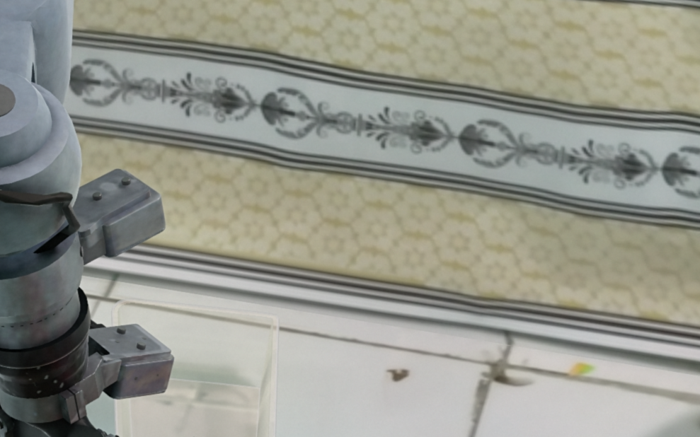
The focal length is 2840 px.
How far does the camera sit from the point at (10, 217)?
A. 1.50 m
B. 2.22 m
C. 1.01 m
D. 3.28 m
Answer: A
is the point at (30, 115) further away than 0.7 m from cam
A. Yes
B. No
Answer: A
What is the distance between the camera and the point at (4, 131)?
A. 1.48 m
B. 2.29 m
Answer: A
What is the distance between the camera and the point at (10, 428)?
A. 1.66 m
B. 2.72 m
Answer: A
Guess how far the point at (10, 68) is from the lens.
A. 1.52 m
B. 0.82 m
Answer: A
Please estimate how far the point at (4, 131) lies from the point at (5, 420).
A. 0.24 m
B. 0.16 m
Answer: A
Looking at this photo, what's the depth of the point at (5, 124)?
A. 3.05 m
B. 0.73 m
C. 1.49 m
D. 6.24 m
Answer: C
